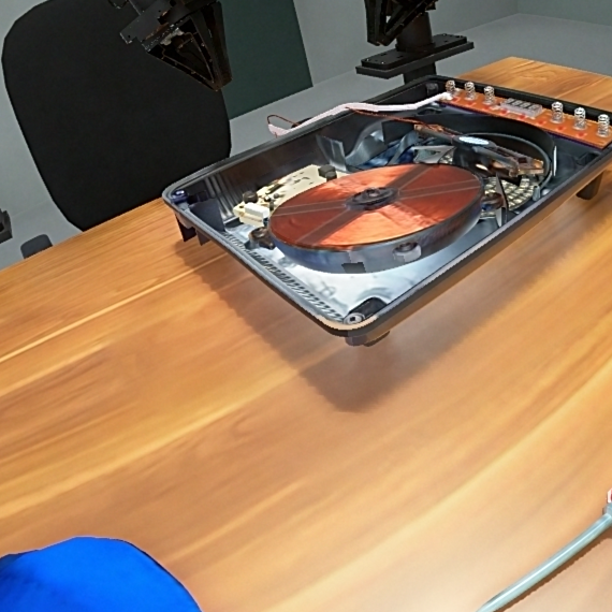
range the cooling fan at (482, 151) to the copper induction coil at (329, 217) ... 5.7 in
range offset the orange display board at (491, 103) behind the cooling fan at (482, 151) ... 3.4 in
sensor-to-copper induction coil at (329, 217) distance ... 14.7 in
